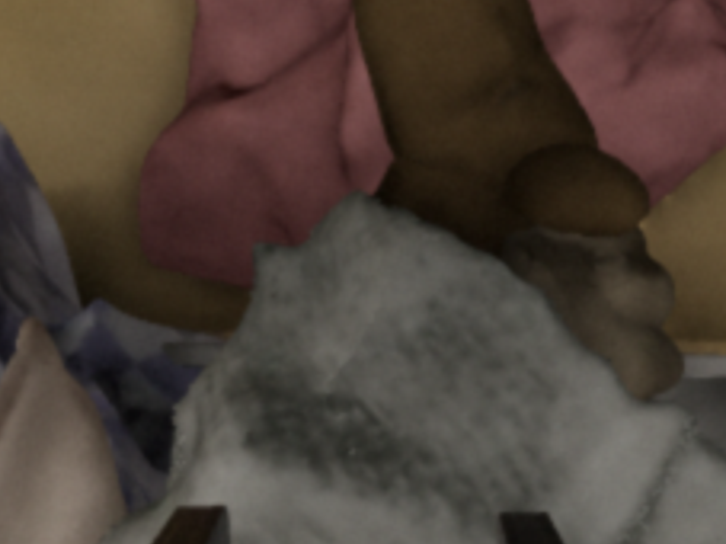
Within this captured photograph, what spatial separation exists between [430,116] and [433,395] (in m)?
0.052

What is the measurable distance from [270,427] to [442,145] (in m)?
0.062

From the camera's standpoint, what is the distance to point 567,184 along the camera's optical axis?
0.217 m

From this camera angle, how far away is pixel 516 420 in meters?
0.219

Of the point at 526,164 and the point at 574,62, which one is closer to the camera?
the point at 526,164

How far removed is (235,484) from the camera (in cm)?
21.6

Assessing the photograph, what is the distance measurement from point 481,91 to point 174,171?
20.9cm

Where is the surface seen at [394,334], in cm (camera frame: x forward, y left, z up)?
(22.2, -0.6, -1.1)

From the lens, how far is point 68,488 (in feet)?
0.812

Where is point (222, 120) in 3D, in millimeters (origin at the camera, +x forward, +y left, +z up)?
(401, 46, 49)

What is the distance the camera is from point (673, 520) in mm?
237

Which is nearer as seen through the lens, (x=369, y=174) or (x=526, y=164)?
(x=526, y=164)

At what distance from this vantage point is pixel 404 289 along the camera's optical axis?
224 mm

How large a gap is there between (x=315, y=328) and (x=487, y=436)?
0.130 ft

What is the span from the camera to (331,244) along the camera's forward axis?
0.243 m

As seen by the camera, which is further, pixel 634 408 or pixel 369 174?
pixel 369 174

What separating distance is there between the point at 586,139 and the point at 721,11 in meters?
0.179

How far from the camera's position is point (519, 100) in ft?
0.750

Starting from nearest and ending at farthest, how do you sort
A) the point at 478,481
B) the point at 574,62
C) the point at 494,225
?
the point at 478,481 < the point at 494,225 < the point at 574,62

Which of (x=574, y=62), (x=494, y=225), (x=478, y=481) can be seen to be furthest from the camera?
(x=574, y=62)

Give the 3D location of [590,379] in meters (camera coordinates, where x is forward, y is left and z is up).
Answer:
(0.219, -0.041, -0.019)

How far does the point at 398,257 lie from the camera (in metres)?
0.226
